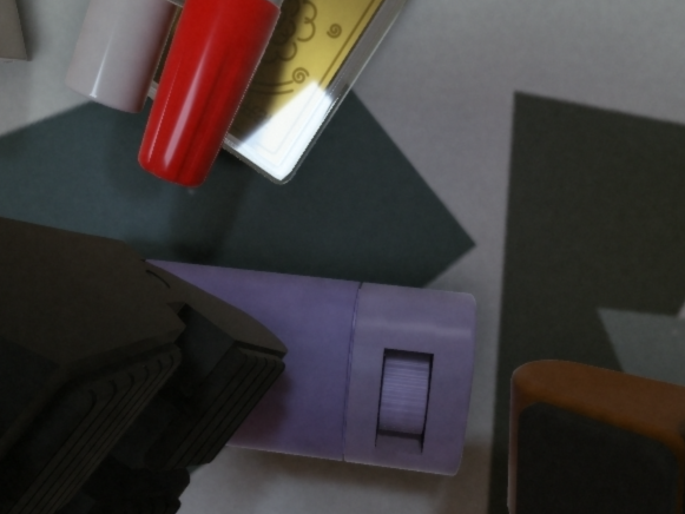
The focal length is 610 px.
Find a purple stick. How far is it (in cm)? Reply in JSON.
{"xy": [419, 386], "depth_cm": 12.1}
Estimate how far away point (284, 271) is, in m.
0.144
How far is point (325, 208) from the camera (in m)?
0.139
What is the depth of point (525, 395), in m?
0.092
